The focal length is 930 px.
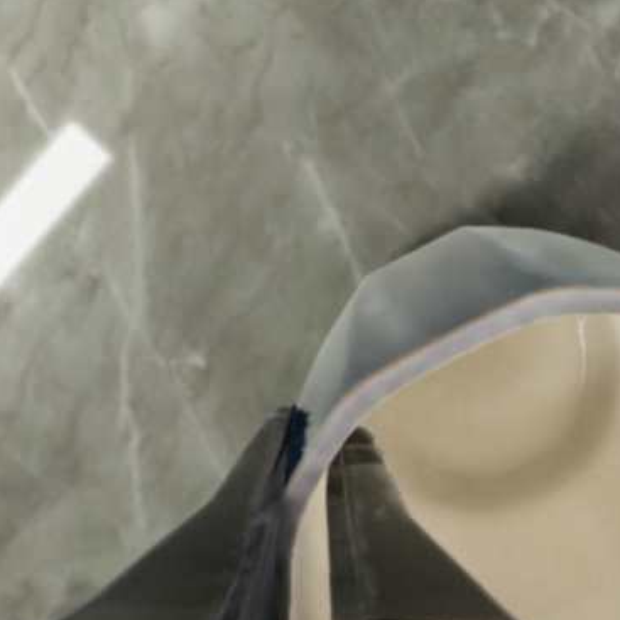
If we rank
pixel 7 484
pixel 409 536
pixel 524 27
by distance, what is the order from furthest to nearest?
1. pixel 7 484
2. pixel 524 27
3. pixel 409 536

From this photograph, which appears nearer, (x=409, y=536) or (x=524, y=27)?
(x=409, y=536)

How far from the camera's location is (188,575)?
8.8 centimetres

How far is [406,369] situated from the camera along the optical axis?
0.343 ft

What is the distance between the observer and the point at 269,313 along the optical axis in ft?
0.726

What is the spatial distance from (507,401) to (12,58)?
0.137 meters

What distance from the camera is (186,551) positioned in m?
0.094

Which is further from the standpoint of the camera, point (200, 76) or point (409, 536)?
point (200, 76)

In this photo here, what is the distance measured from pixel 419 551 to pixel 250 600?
18mm

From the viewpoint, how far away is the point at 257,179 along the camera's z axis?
0.215 m

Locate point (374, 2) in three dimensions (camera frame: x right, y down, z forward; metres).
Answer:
(0.014, -0.069, 0.207)

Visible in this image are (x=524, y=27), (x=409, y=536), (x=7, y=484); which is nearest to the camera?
(x=409, y=536)

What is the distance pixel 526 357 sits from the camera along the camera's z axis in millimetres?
213

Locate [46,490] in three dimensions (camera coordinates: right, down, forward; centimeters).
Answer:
(-6.5, 4.5, 23.2)

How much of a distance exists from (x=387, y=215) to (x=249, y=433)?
6.3cm

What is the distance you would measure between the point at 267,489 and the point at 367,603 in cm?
2.9

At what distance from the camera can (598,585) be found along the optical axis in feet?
0.585

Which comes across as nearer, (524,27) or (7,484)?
(524,27)

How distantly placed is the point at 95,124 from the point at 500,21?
95 mm

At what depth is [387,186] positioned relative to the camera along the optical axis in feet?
0.705

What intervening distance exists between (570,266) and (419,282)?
30mm

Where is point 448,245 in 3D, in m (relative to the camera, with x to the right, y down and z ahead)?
(0.025, -0.012, 0.168)

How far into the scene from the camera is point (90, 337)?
0.224 m
